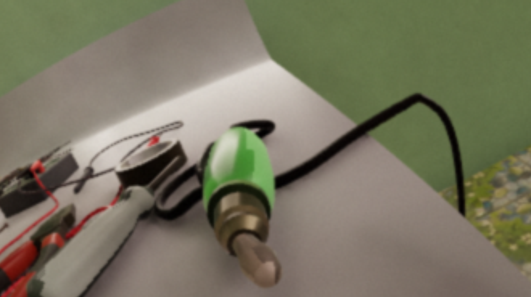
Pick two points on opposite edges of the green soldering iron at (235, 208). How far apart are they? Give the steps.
Real size ≈ 2.6 cm
Endpoints: (206, 212), (273, 205)
Size in pixels = √((273 − 206)² + (212 − 205)²) = 67 px
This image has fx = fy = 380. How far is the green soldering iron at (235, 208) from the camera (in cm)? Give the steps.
Depth = focal length × real size ÷ size in pixels = 380 × 2.6 ÷ 67 = 14.7 cm
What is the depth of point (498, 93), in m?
1.153
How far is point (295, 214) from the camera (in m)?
0.165
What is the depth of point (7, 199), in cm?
42.0
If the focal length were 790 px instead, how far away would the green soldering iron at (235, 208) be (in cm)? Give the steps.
Depth = focal length × real size ÷ size in pixels = 790 × 2.6 ÷ 67 = 30.7 cm
